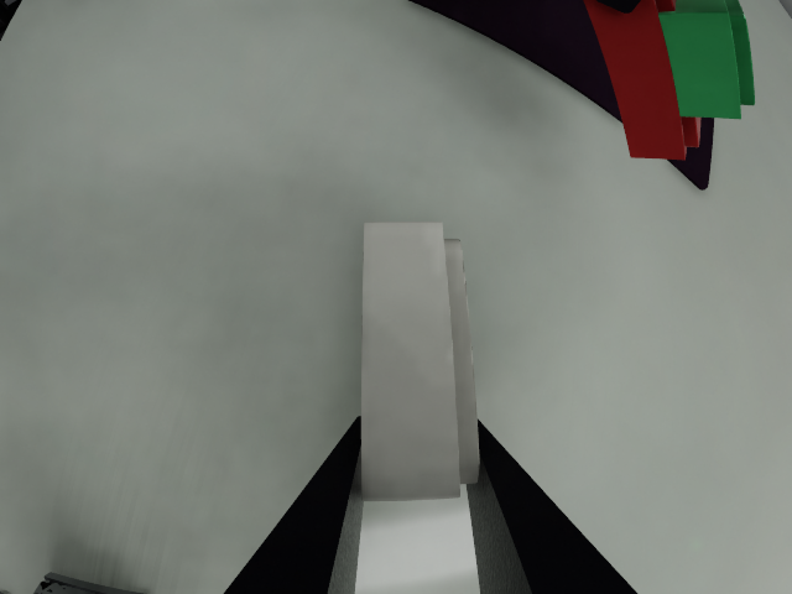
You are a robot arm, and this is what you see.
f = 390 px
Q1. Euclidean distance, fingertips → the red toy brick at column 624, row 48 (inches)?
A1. Roughly 4.5 inches

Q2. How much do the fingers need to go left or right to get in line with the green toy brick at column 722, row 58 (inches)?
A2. 3.0 inches right

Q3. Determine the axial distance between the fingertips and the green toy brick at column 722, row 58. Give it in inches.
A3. Roughly 0.9 inches

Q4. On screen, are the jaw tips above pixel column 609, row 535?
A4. Yes

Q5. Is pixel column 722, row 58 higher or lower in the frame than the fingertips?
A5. Higher

